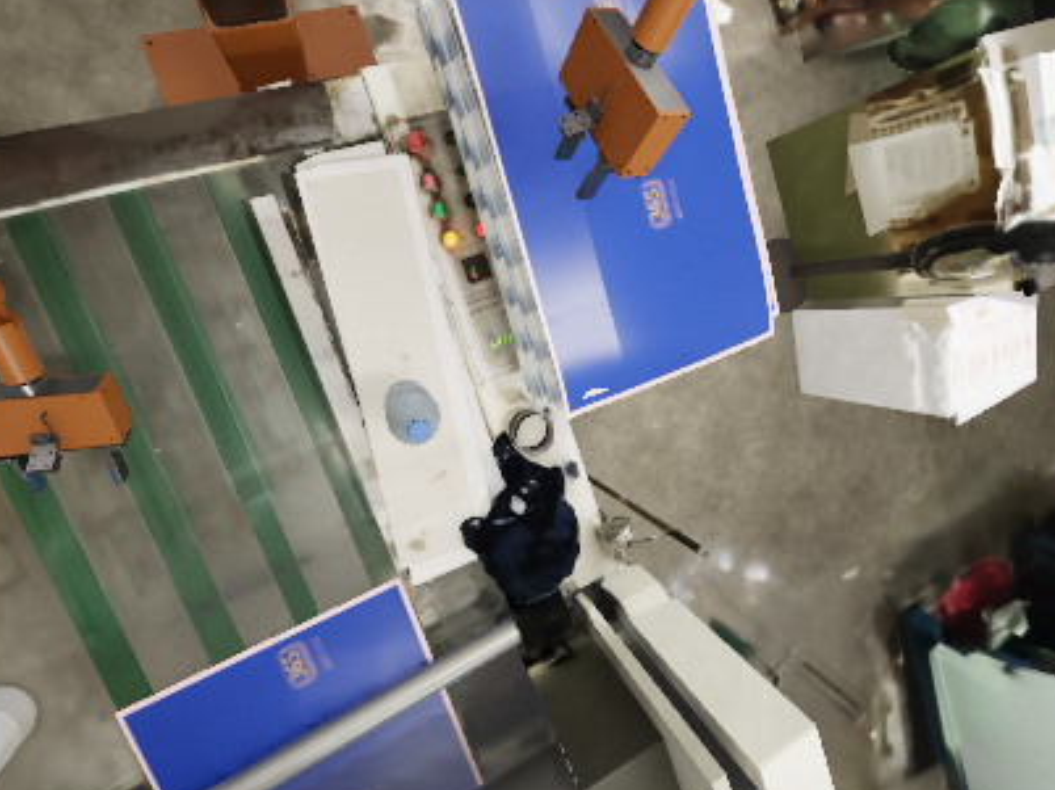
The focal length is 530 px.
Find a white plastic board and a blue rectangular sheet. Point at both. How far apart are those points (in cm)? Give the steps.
White plastic board: at (345, 211), depth ~ 92.2 cm
Blue rectangular sheet: at (308, 667), depth ~ 96.3 cm
Gap in the image plane ~ 83.0 cm
Depth gap = 96.3 - 92.2 = 4.1 cm
Distance = sqrt(gap in the image plane**2 + depth gap**2) = sqrt(83.0**2 + 4.1**2) = 83.1 cm
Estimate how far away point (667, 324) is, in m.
0.93
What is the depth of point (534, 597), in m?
1.02
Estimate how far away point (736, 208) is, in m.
0.99
